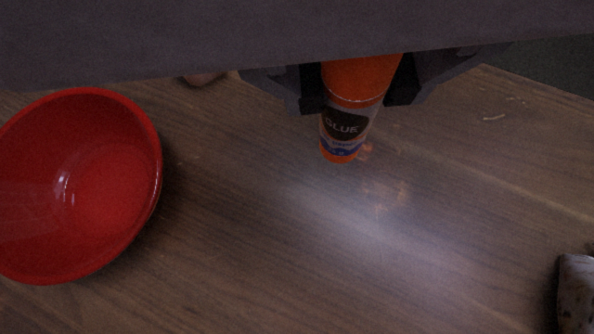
Input: I'd like the distance from the camera to the red bowl at column 51, row 164. Give it in meters.
Output: ~0.266 m.
Input: How far does the camera sit from pixel column 561, row 211 in meters?
Output: ~0.235 m.
Input: Depth to the orange glue stick at column 342, row 132, please. Give it in meters.
Output: ~0.122 m.
Input: Tell which is farther away: pixel column 71, row 141 or pixel column 571, row 266.
Output: Pixel column 71, row 141.
Input: What is the depth value of pixel column 161, row 302 in meters?
Output: ~0.242 m.
Input: Say the depth of pixel column 309, row 329. Give it in meters.
Output: ~0.228 m.
Input: Range to pixel column 94, row 160 in meters?
Output: ~0.280 m.
